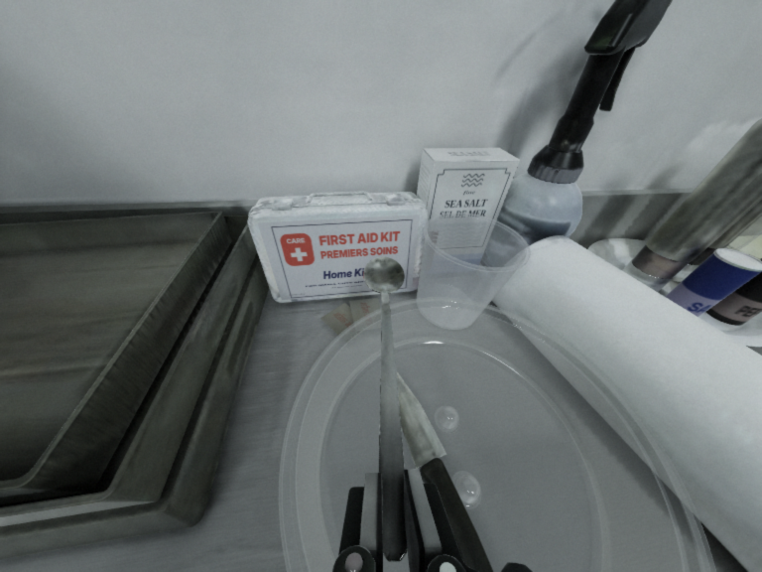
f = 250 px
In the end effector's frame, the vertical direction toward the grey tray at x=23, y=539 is down.
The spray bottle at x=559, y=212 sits 30.9 cm from the gripper's fingertips.
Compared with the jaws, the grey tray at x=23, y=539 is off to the left.
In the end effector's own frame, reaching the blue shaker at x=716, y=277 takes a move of 38.8 cm right, 11.4 cm up and 17.0 cm forward.
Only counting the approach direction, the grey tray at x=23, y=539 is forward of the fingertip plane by 4.1 cm.
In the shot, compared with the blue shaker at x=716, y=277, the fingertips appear lower.
